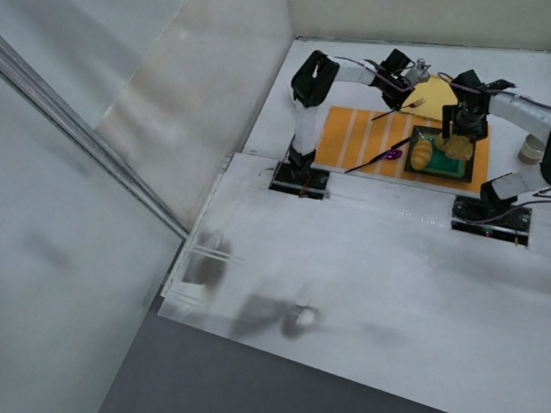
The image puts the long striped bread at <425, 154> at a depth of 1.135 m.
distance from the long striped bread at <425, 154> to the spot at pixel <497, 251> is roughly 0.363 m
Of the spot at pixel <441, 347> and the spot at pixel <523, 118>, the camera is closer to the spot at pixel <523, 118>.
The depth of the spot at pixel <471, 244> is 1.015 m.
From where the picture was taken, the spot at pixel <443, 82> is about 1.313 m away.
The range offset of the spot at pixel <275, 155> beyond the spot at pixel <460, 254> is 0.302 m.
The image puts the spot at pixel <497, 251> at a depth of 0.993 m.
